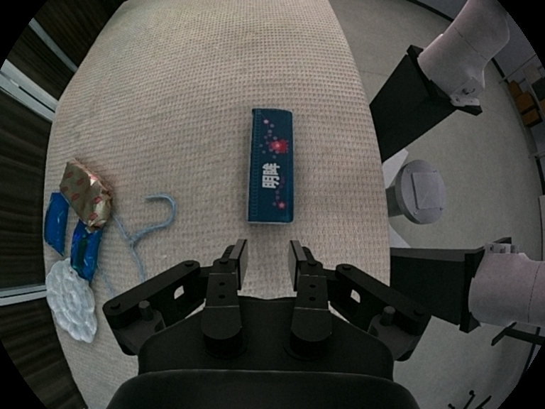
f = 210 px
Query: Tell me how far into the scene the gold snack packet at 76,187 sits, measured from the camera.
[1] 121 mm [2] 501 mm [3] 246 mm [4] 59 mm
Result: 3
Query: Would you say the blue packet at 86,252 lies more than 500 mm from where the camera is?
[1] No [2] Yes
Result: 1
Query: What distance separates the blue glasses case at 273,167 from the camera?
[1] 257 mm [2] 121 mm
Result: 1
Query: What's the distance to the white flower shaped tray at 72,299 from the camera position?
[1] 244 mm [2] 390 mm
Result: 1
Query: By how much does the camera's distance to the spot at pixel 42,204 exceed its distance to the light blue bent wire at 149,197?
[1] 47 mm [2] 339 mm [3] 176 mm [4] 91 mm
Result: 4
Query: What's the range from the camera to the spot at pixel 489,264?
[1] 231 mm [2] 134 mm
Result: 1
